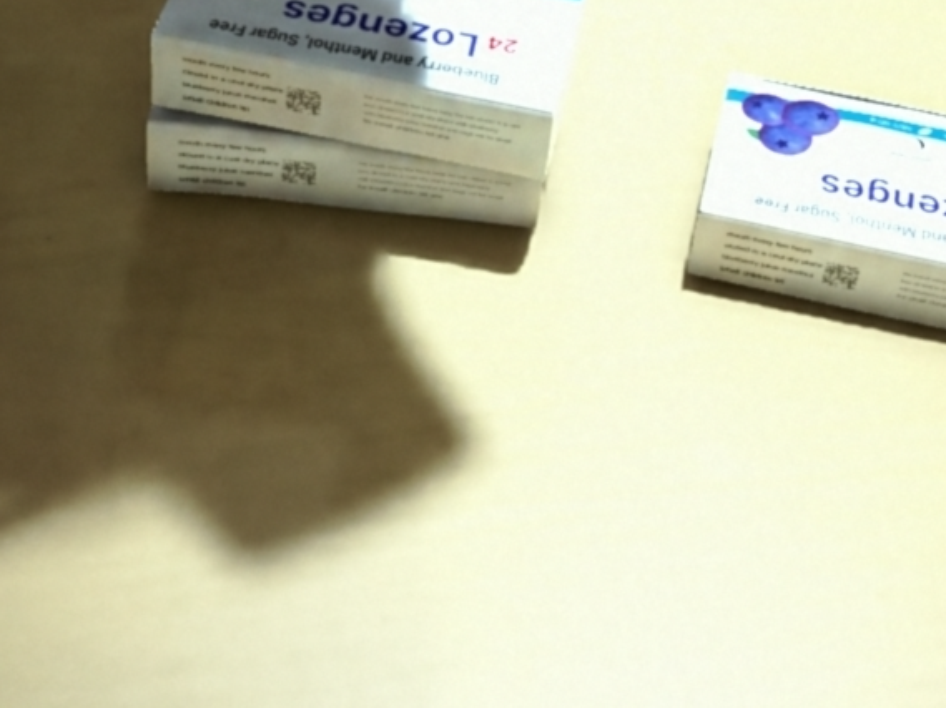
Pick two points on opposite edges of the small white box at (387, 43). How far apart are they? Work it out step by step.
Actual size ≈ 12.3 cm
Opposite edges: (167, 0), (571, 79)
Size in pixels = √((571 − 167)² + (79 − 0)²) = 412 px
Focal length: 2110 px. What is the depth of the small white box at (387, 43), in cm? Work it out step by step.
Depth = focal length × actual size ÷ size in pixels = 2110 × 12.3 ÷ 412 = 63.0 cm
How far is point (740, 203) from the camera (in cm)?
63.8
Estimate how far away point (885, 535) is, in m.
0.589
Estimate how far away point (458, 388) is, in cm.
60.8
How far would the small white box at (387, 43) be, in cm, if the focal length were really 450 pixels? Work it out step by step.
Depth = focal length × actual size ÷ size in pixels = 450 × 12.3 ÷ 412 = 13.4 cm
